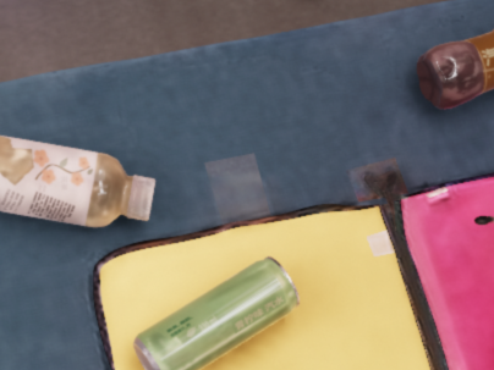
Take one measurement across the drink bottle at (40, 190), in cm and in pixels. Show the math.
True span ≈ 6.9 cm
Opposite edges: (36, 217), (49, 144)
Span in the image = √((49 - 36)² + (217 - 144)²) = 74 px
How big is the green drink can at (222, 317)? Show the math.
True span ≈ 15.4 cm
Opposite edges: (144, 367), (289, 276)
Span in the image = √((289 - 144)² + (367 - 276)²) = 171 px
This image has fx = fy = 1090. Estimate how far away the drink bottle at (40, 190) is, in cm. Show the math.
Depth = focal length · true span / span in the image = 1090 · 6.9 / 74 = 101.6 cm
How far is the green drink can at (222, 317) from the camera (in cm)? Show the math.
Depth = focal length · true span / span in the image = 1090 · 15.4 / 171 = 98.2 cm
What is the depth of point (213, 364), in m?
1.001
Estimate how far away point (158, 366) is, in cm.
94.2
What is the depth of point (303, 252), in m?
1.041
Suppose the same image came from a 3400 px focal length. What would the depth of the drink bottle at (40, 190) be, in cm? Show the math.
Depth = focal length · true span / span in the image = 3400 · 6.9 / 74 = 317.0 cm
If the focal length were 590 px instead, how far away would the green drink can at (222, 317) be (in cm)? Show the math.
Depth = focal length · true span / span in the image = 590 · 15.4 / 171 = 53.1 cm
